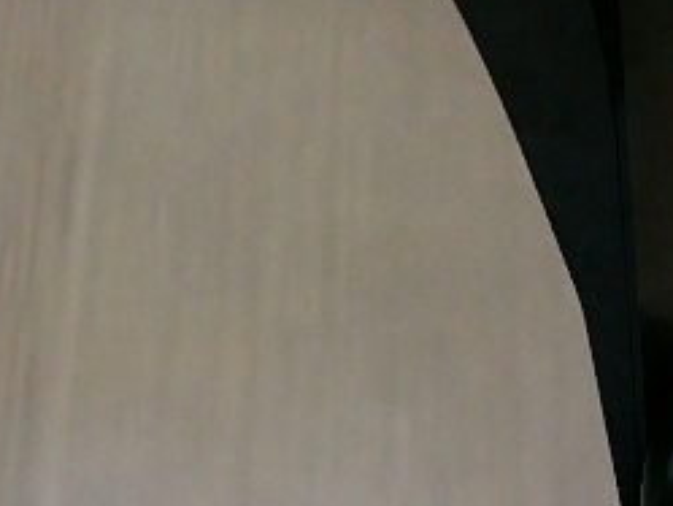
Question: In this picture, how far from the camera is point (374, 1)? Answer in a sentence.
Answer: It's about 40.5 cm away.

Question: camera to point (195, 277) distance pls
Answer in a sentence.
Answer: Its depth is about 39.2 cm.

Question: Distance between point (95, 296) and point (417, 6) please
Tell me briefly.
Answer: ~10.6 cm

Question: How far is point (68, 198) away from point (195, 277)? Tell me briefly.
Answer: roughly 4.5 cm

